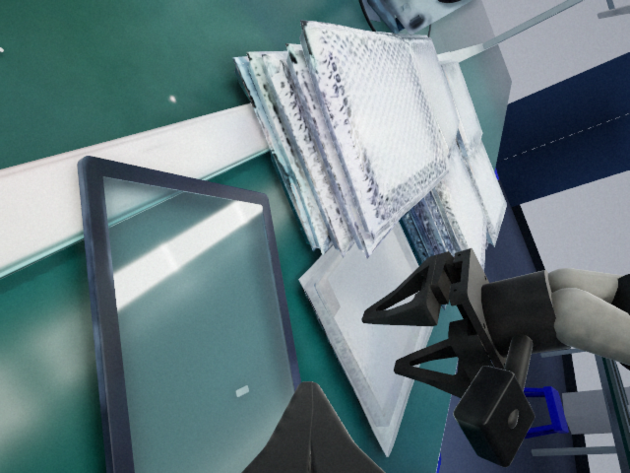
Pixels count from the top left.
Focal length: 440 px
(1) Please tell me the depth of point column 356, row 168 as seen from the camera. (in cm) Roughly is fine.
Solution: 38 centimeters
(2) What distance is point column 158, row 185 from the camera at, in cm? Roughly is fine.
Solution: 28 centimeters
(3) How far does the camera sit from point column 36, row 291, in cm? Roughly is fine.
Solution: 21 centimeters
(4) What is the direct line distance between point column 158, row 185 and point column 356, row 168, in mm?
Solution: 169 millimeters
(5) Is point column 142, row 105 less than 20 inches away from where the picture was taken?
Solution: Yep
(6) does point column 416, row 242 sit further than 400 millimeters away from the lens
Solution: Yep
